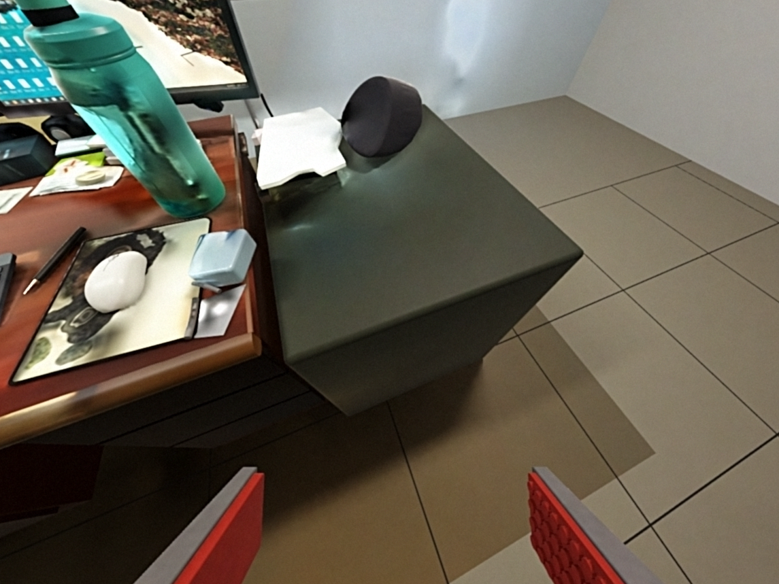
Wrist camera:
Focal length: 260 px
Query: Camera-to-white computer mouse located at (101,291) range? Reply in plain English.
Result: Close to 0.352m.
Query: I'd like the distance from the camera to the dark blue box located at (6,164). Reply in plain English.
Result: It's about 0.528m away.
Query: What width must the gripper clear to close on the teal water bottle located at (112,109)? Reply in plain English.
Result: About 0.112m, judging by the image.
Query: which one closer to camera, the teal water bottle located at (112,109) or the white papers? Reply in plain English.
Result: the teal water bottle
